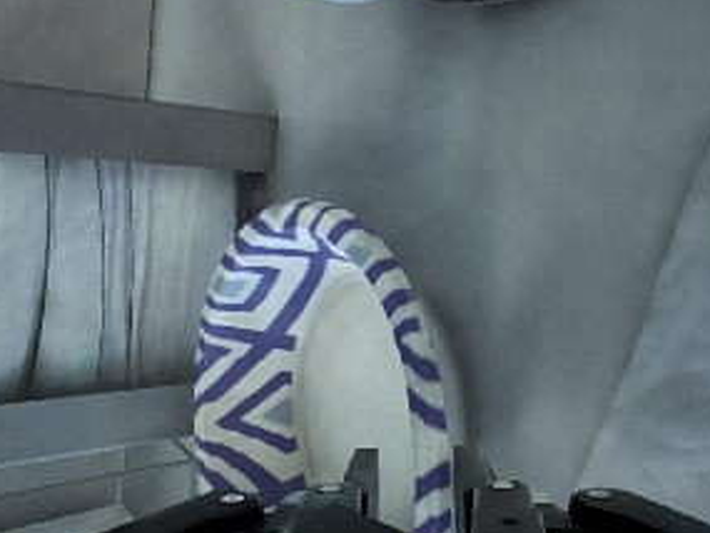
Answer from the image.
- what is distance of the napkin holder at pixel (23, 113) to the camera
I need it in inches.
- 10.4 in
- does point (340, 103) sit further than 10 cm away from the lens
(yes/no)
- yes
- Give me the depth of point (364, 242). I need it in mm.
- 206 mm
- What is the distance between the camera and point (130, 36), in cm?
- 43.5 cm
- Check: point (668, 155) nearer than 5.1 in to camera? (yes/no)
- no
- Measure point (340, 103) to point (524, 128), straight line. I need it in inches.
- 3.8 in
